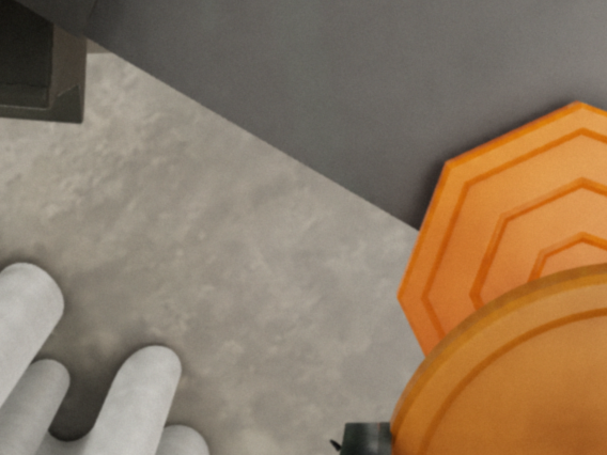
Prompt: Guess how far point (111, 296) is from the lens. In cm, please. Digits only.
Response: 108.5

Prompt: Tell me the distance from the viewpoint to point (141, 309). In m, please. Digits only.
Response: 1.085

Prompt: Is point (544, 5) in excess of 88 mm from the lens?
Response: Yes

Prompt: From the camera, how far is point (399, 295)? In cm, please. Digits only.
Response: 20.8

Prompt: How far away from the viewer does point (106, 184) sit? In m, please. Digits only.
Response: 1.068

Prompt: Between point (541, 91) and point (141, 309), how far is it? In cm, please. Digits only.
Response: 90.8

